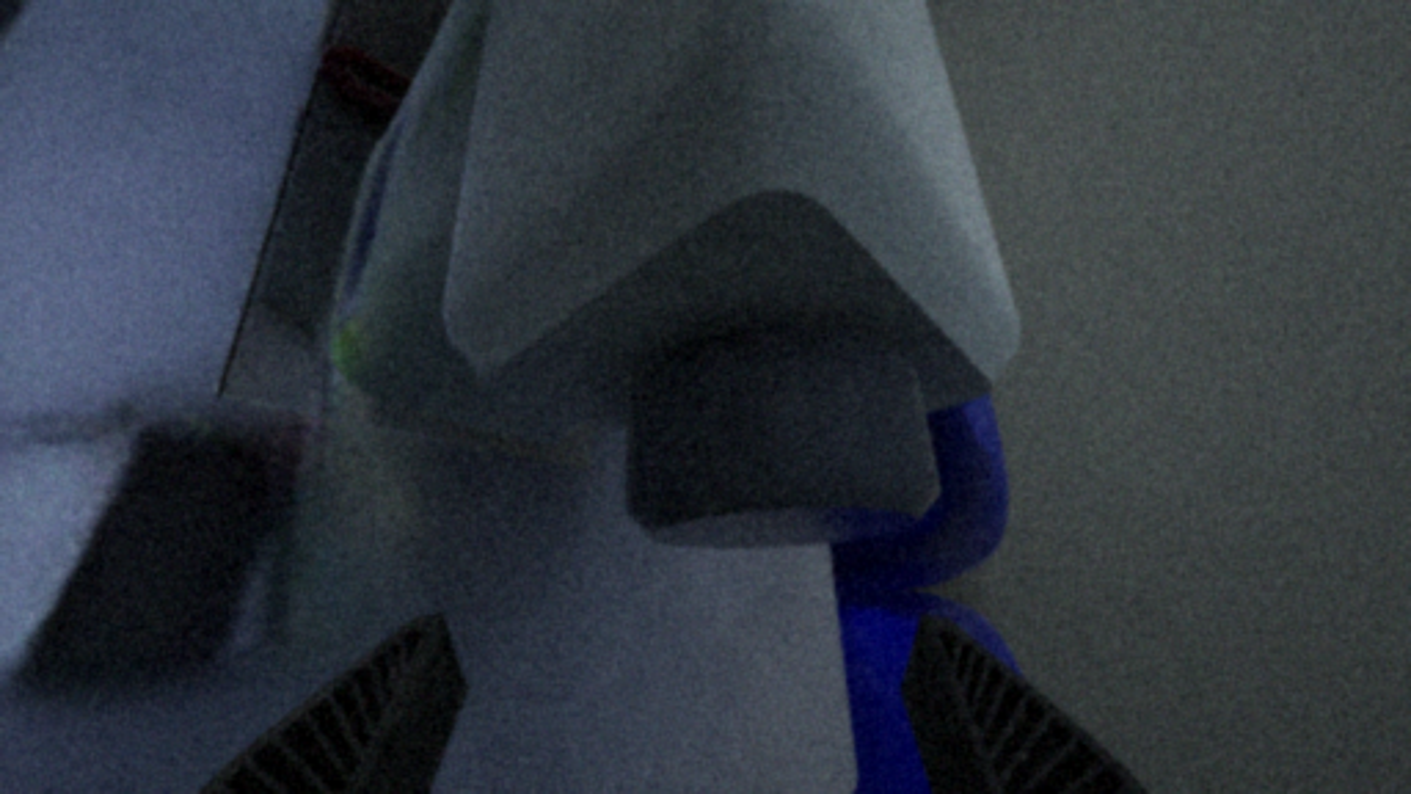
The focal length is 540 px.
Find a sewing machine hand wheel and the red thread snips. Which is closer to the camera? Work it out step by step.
Sewing machine hand wheel: at (836, 414), depth ≈ 10.6 cm
Red thread snips: at (348, 64), depth ≈ 26.5 cm
Comparison: 10.6 < 26.5
Closer to the camera: sewing machine hand wheel
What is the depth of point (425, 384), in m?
0.243
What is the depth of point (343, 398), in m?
0.235
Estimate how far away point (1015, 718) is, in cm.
9.2
